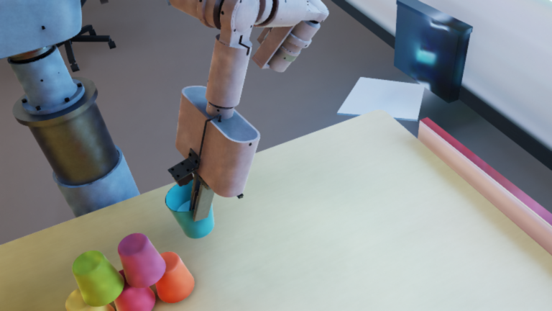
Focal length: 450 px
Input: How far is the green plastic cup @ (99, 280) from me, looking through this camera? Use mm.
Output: Looks like 778 mm.
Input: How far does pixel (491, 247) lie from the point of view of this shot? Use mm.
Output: I'd say 902 mm.
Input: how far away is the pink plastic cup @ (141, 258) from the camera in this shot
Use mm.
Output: About 790 mm from the camera.
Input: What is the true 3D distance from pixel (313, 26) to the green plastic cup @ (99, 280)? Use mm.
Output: Estimated: 576 mm.
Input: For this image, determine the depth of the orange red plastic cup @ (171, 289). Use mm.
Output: The orange red plastic cup @ (171, 289) sits about 866 mm away.
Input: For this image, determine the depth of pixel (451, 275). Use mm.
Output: It's roughly 864 mm from the lens.
